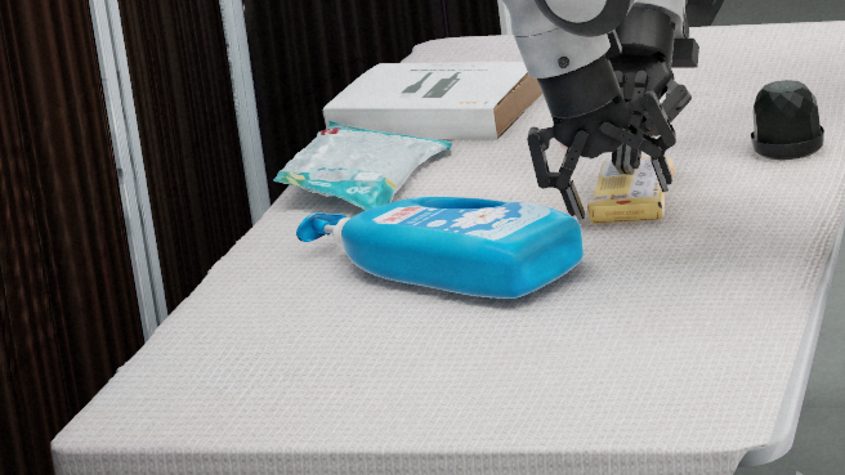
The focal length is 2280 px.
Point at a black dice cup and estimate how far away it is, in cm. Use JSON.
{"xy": [788, 111], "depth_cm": 245.9}
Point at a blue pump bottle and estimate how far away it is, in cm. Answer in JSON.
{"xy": [412, 232], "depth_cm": 220.4}
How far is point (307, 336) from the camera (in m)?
2.133
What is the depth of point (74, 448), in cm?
194.7
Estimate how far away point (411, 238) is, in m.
2.200
